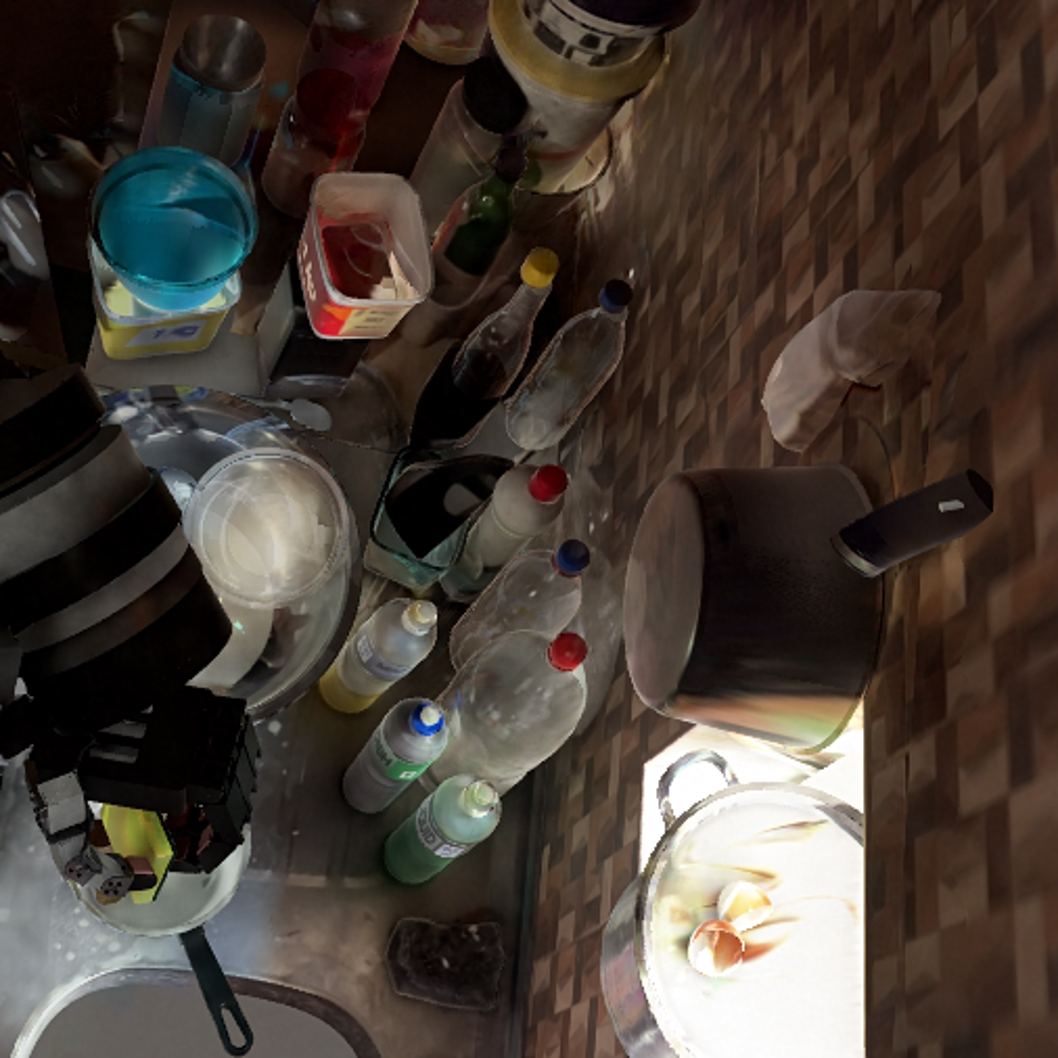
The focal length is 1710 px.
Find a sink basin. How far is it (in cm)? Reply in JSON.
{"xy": [348, 1023], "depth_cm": 161.3}
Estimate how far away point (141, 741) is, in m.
1.430
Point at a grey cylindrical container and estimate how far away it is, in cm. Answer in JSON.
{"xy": [220, 55], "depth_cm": 181.2}
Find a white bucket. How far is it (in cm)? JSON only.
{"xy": [563, 90], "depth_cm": 177.4}
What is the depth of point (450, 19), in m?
2.046
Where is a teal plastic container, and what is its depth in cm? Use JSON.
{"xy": [157, 218], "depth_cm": 175.6}
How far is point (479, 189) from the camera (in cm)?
181.9
